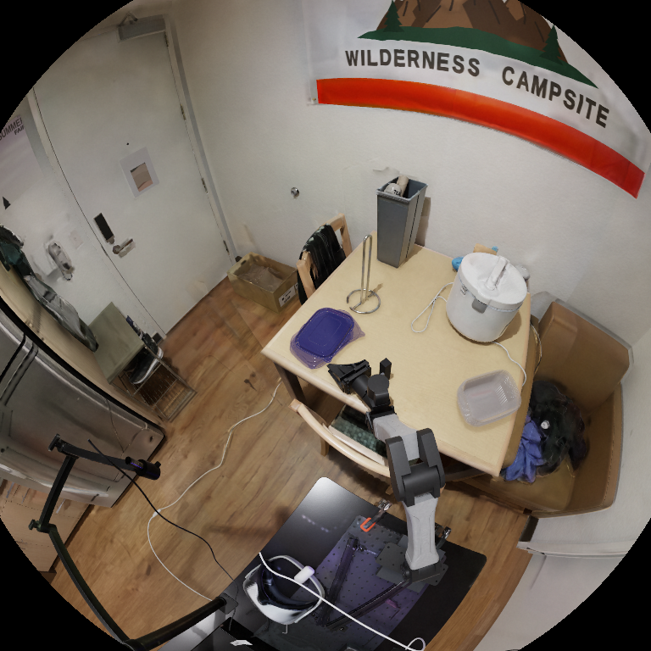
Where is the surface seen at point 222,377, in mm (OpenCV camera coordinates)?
(-731, 370, 1727)

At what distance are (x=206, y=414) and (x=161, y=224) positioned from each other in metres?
1.41

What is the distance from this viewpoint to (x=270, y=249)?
2.04m

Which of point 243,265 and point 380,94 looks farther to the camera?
point 243,265

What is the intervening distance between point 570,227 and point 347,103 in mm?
1108

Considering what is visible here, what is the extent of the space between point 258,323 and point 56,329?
146.2 cm

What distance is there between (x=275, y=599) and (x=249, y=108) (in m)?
2.15

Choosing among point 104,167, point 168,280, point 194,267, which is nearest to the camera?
point 104,167

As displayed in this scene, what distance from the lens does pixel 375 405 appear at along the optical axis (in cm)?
64.4

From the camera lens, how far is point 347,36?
591mm

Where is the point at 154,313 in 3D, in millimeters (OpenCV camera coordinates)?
(-1405, -101, 1826)

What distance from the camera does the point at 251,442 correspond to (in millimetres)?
1438

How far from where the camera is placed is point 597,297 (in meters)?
0.75

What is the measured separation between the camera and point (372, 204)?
1243mm

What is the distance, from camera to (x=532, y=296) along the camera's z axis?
1.02 m

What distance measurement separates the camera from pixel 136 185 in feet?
4.07

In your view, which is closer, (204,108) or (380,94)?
(380,94)
